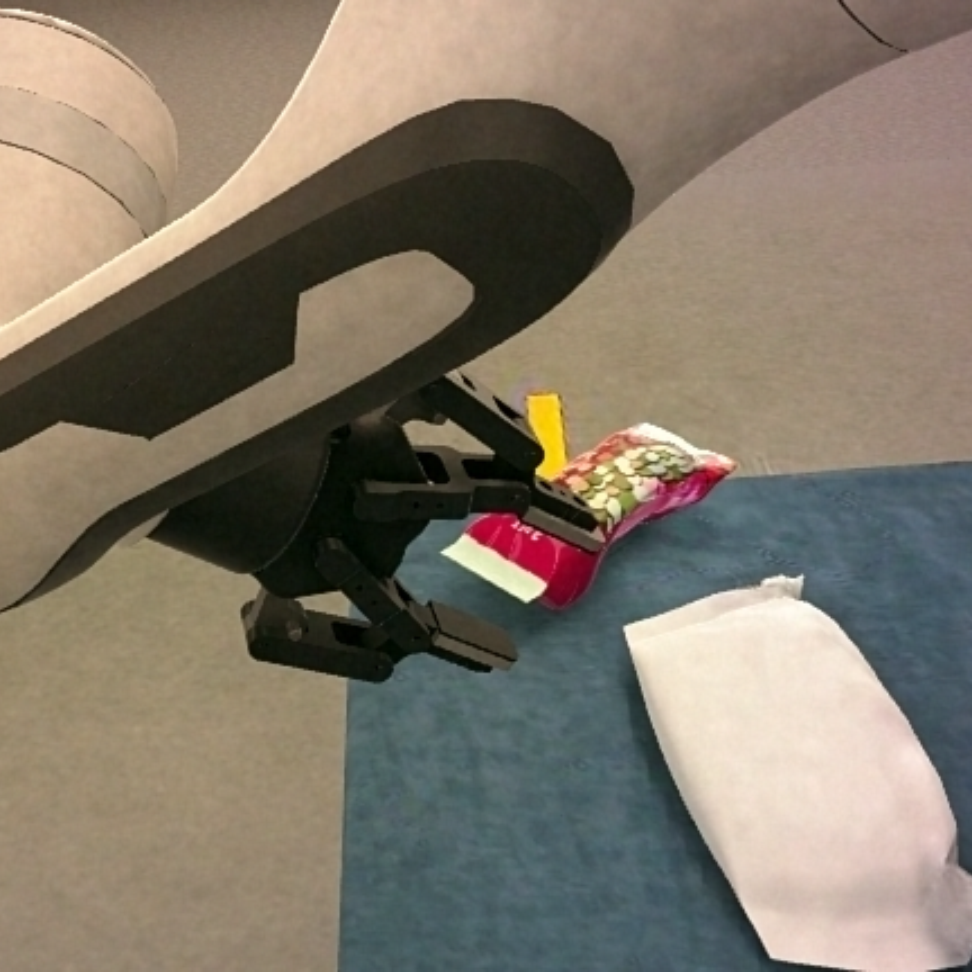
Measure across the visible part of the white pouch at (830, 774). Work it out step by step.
Real size ≈ 10.4 cm
Opposite edges: (708, 847), (910, 727)
Apparent size = √((910 − 708)² + (847 − 727)²) = 235 px
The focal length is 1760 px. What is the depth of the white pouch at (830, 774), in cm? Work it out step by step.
Depth = focal length × real size ÷ apparent size = 1760 × 10.4 ÷ 235 = 77.9 cm
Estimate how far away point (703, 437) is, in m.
2.465
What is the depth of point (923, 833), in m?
0.725
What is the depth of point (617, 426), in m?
2.516
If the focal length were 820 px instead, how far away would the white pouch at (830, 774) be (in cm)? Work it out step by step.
Depth = focal length × real size ÷ apparent size = 820 × 10.4 ÷ 235 = 36.3 cm
